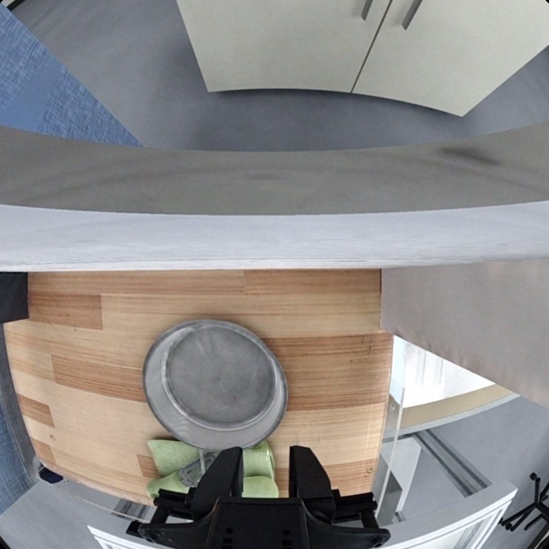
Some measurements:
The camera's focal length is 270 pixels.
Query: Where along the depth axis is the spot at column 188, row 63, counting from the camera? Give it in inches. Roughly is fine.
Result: 28 inches
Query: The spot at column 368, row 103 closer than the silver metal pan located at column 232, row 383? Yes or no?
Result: no
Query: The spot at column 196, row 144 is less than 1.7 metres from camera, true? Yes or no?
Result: yes
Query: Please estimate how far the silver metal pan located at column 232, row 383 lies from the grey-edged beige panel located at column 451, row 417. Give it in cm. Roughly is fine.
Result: 31 centimetres
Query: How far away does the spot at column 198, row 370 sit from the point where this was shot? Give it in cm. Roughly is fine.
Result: 18 centimetres
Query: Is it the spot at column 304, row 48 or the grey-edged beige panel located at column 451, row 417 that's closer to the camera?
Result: the grey-edged beige panel located at column 451, row 417
